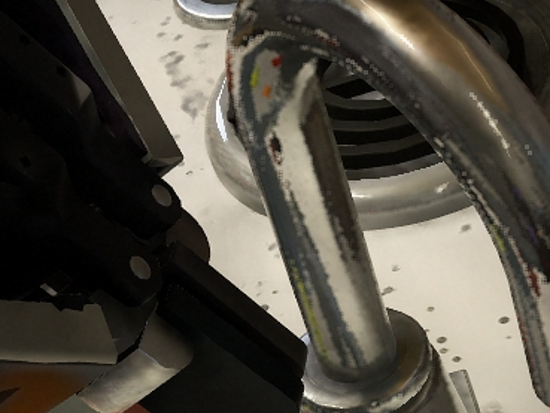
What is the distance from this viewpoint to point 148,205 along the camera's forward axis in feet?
1.037

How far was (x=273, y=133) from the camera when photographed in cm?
35.0

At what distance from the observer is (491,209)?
0.289m

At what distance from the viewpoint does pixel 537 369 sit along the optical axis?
1.014 ft

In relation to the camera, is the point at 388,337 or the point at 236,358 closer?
the point at 236,358

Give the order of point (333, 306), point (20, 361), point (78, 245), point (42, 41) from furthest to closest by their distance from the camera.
point (333, 306) → point (42, 41) → point (78, 245) → point (20, 361)

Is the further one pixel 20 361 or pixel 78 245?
pixel 78 245

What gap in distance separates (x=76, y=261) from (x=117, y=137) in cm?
3.9

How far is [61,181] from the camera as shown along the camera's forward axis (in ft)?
0.974

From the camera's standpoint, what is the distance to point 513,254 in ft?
0.958

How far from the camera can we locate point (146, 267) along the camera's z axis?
30.7 centimetres

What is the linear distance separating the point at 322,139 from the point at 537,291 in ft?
0.251

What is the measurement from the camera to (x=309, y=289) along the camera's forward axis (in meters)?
0.378

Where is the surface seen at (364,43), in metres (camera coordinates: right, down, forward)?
(0.015, -0.027, 0.294)

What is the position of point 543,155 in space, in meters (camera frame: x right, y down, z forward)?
(0.044, -0.008, 0.286)

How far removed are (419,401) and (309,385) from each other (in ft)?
0.083

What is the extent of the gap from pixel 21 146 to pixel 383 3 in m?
0.065
